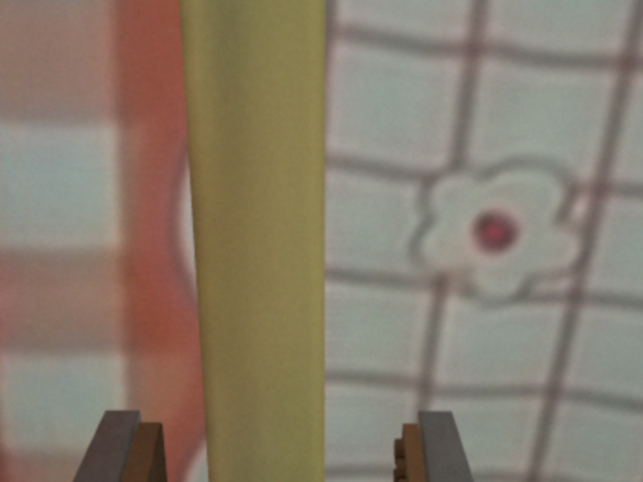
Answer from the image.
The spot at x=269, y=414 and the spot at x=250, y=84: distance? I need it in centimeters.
3.7 centimeters
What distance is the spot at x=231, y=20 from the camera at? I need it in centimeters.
9.3 centimeters
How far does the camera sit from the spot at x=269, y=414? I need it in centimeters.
11.3 centimeters
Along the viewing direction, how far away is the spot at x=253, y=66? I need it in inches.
3.7 inches
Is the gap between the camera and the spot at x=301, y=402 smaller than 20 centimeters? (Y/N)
Y
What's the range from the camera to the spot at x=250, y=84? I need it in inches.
3.8 inches
